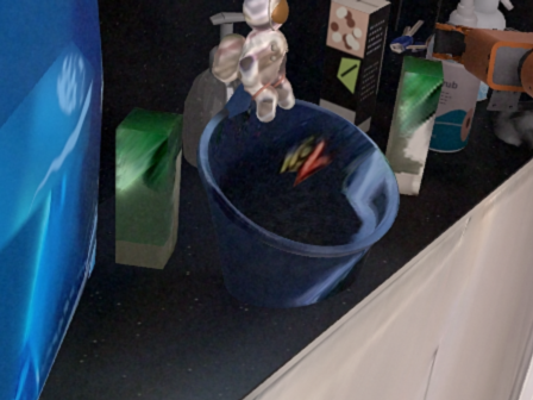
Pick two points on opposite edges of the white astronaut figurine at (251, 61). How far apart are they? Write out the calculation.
True size ~ 6.0 cm
Endpoints: (213, 64), (286, 59)
Size in the image = sqrt((286 - 213)**2 + (64 - 59)**2) = 73 px
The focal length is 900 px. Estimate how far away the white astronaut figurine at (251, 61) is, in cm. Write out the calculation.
Distance from the camera = focal length * true size / size in the image = 900 * 6.0 / 73 = 74.0 cm
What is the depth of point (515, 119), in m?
1.092
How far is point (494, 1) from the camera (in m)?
1.095
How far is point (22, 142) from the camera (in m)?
0.548
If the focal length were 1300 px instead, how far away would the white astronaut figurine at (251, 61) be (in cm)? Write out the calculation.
Distance from the camera = focal length * true size / size in the image = 1300 * 6.0 / 73 = 106.8 cm
